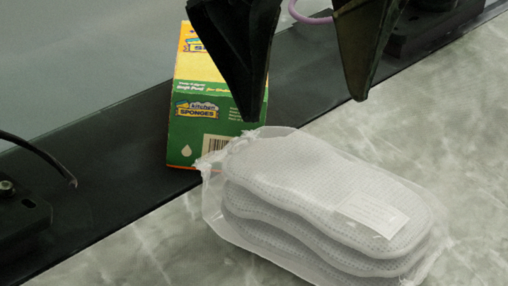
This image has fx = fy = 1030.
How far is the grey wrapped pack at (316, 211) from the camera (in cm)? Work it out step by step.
Real size ≈ 17.9 cm
Opposite edges: (199, 157), (433, 265)
Size in the image = √((433 - 199)² + (265 - 157)²) = 258 px
Depth = focal length · real size / size in the image = 1030 · 17.9 / 258 = 71.5 cm
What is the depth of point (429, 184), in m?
0.820
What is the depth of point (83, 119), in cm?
81.1
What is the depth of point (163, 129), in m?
0.820
